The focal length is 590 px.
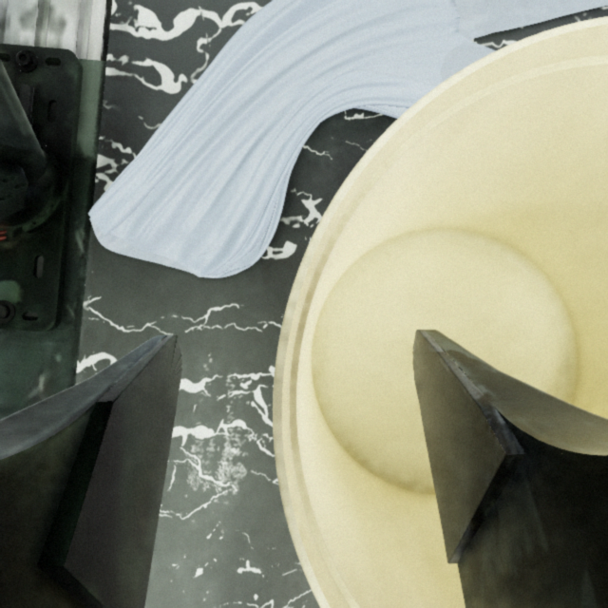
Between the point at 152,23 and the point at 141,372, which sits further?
the point at 152,23

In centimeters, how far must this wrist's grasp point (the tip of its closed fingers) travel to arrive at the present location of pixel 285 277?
27.6

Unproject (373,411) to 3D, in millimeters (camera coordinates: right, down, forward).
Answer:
(50, 77, 416)

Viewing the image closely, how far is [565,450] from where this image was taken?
0.222 ft

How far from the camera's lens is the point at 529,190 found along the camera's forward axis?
1.059 ft

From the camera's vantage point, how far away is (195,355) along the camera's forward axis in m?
0.415

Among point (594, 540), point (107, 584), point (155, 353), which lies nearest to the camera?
point (594, 540)

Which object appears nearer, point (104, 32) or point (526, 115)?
point (526, 115)

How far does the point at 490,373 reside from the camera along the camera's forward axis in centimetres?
10.9

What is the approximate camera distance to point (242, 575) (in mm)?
411

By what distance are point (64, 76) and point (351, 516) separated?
0.350 metres

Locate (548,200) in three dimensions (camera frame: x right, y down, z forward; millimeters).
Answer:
(138, -58, 330)

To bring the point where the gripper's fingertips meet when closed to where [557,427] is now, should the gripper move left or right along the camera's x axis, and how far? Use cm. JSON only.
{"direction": "right", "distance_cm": 3.7}

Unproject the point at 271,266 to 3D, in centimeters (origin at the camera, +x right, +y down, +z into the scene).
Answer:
(-2.3, -2.7, 42.0)

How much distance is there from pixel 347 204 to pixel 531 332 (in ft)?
0.950

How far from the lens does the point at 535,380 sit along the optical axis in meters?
0.421

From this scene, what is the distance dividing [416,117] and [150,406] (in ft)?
0.370

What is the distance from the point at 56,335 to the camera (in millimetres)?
416

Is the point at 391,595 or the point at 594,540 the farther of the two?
the point at 391,595

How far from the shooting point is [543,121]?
0.775ft

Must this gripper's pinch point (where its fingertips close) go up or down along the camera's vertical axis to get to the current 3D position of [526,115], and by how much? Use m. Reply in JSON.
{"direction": "up", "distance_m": 0.077}

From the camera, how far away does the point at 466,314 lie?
421 mm

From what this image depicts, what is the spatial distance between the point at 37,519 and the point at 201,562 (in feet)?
1.204

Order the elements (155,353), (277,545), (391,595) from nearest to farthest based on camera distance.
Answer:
(155,353) → (391,595) → (277,545)

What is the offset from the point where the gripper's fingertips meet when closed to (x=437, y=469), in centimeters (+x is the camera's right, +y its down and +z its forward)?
(3.1, 3.3, -1.4)

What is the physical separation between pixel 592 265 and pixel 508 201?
2.77 inches

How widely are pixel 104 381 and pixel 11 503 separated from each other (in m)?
0.039
